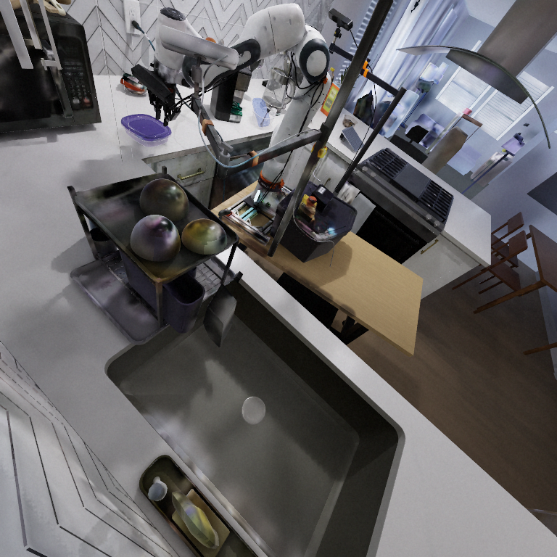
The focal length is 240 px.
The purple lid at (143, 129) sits 1.028 meters from the camera.
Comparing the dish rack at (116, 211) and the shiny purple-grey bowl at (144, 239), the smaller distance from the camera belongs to the shiny purple-grey bowl.
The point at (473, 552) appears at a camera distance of 0.628 meters.
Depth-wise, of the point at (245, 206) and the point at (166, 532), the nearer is the point at (166, 532).
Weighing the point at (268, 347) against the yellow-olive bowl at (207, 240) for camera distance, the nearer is the yellow-olive bowl at (207, 240).
